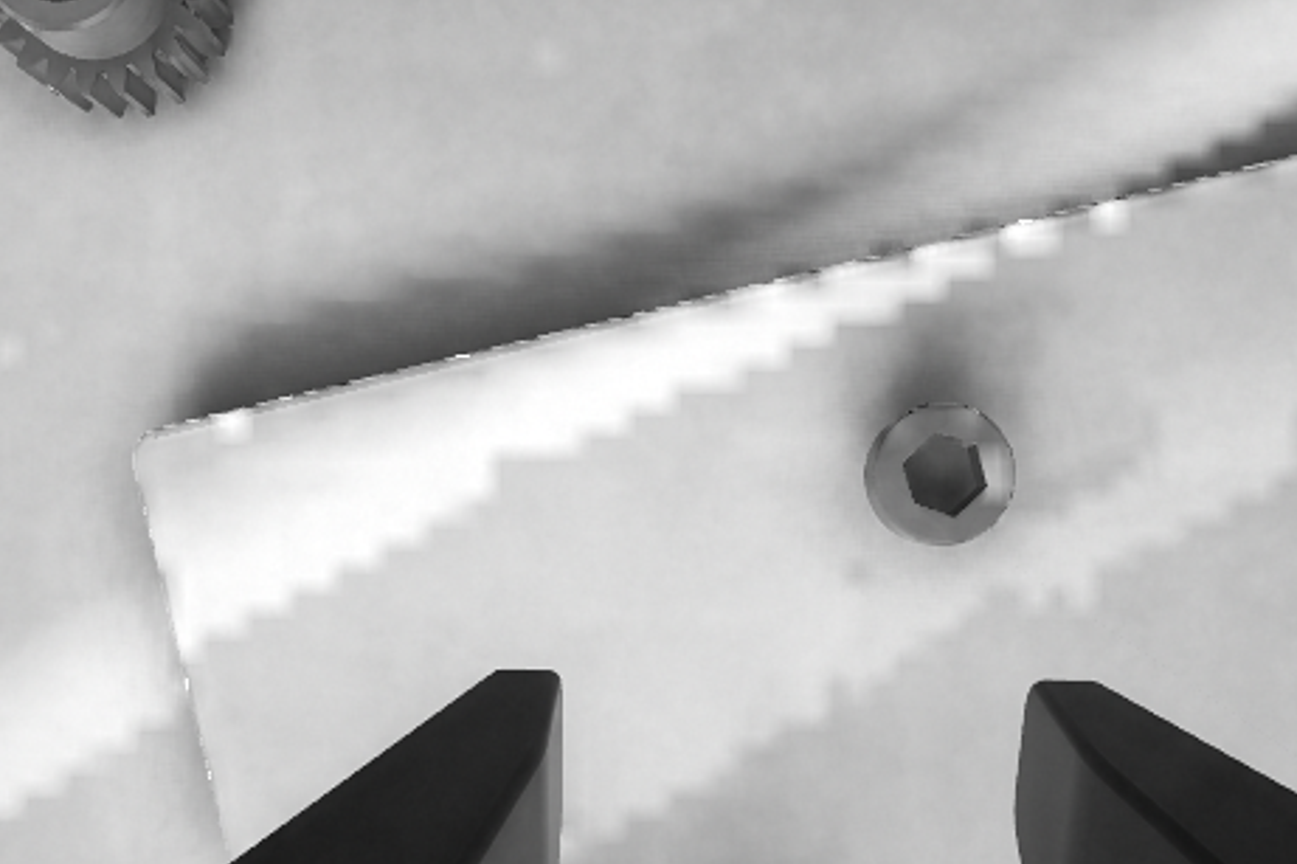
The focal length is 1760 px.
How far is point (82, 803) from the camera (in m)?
0.18
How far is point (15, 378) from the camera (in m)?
0.18
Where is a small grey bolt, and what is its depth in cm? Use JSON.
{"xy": [910, 491], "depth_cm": 15.8}
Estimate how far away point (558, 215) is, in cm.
18.5
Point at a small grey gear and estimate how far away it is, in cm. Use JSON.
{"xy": [113, 23], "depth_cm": 16.7}
